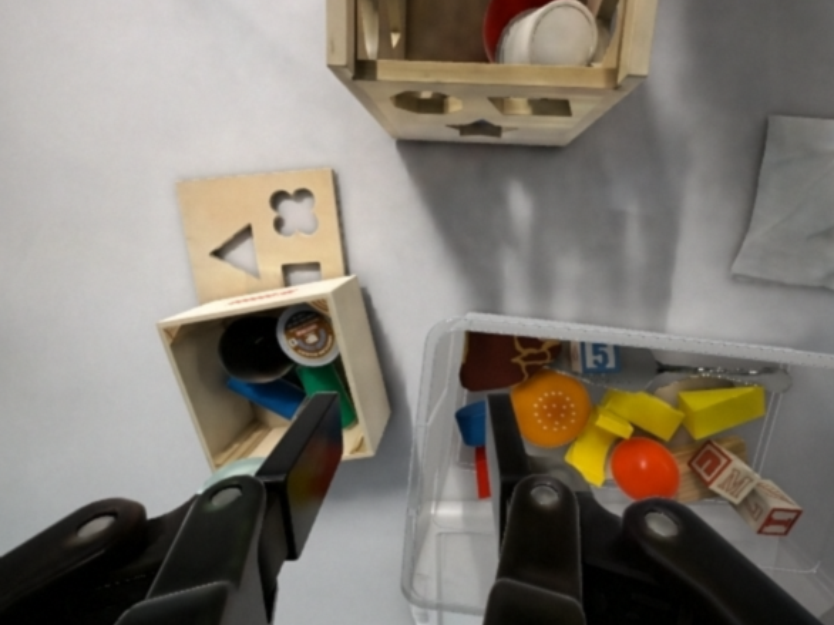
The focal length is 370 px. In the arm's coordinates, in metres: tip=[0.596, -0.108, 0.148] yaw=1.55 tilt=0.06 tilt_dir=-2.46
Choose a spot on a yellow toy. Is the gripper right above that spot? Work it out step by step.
Yellow toy: pixel (726, 412)
Spot straight below the gripper: (439, 333)
Offset right in the image ≈ 0.227 m
Offset up in the image ≈ -0.089 m
Image right, in the arm's axes = (cos(yaw), sin(yaw)) = (cos(1.55), sin(1.55)) = (0.021, 1.000)
Image up, in the arm's axes = (-sin(yaw), cos(yaw)) = (-1.000, 0.021)
Move = offset right × image right + offset up × image up = 0.227 × (0.021, 1.000) + (-0.089) × (-1.000, 0.021) = (0.094, 0.225) m
New position = tip + move = (0.596, -0.108) + (0.094, 0.225) = (0.690, 0.117) m
Length of the move = √(0.094² + 0.225²) = 0.244 m
Lined up (within 0.02 m)? 0.244 ≥ 0.02, so no
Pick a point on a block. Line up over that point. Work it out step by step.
Block: pixel (727, 467)
Spot straight below the gripper: (439, 333)
Offset right in the image ≈ 0.222 m
Offset up in the image ≈ -0.127 m
Image right, in the arm's axes = (cos(yaw), sin(yaw)) = (cos(1.55), sin(1.55)) = (0.021, 1.000)
Image up, in the arm's axes = (-sin(yaw), cos(yaw)) = (-1.000, 0.021)
Move = offset right × image right + offset up × image up = 0.222 × (0.021, 1.000) + (-0.127) × (-1.000, 0.021) = (0.132, 0.219) m
New position = tip + move = (0.596, -0.108) + (0.132, 0.219) = (0.728, 0.111) m
Length of the move = √(0.132² + 0.219²) = 0.256 m
Lined up already (within 0.02 m)? 0.256 ≥ 0.02, so no
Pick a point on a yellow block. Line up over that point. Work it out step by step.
Yellow block: pixel (624, 405)
Spot straight below the gripper: (439, 333)
Offset right in the image ≈ 0.149 m
Offset up in the image ≈ -0.090 m
Image right, in the arm's axes = (cos(yaw), sin(yaw)) = (cos(1.55), sin(1.55)) = (0.021, 1.000)
Image up, in the arm's axes = (-sin(yaw), cos(yaw)) = (-1.000, 0.021)
Move = offset right × image right + offset up × image up = 0.149 × (0.021, 1.000) + (-0.090) × (-1.000, 0.021) = (0.093, 0.147) m
New position = tip + move = (0.596, -0.108) + (0.093, 0.147) = (0.689, 0.039) m
Length of the move = √(0.093² + 0.147²) = 0.174 m
Lined up already (within 0.02 m)? 0.174 ≥ 0.02, so no
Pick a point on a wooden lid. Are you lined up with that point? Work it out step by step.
Wooden lid: pixel (208, 217)
Spot straight below the gripper: (439, 333)
Offset right in the image ≈ -0.204 m
Offset up in the image ≈ 0.067 m
Image right, in the arm's axes = (cos(yaw), sin(yaw)) = (cos(1.55), sin(1.55)) = (0.021, 1.000)
Image up, in the arm's axes = (-sin(yaw), cos(yaw)) = (-1.000, 0.021)
Move = offset right × image right + offset up × image up = -0.204 × (0.021, 1.000) + 0.067 × (-1.000, 0.021) = (-0.071, -0.203) m
New position = tip + move = (0.596, -0.108) + (-0.071, -0.203) = (0.525, -0.311) m
Length of the move = √((-0.071)² + (-0.203)²) = 0.215 m
Lined up (within 0.02 m)? 0.215 ≥ 0.02, so no
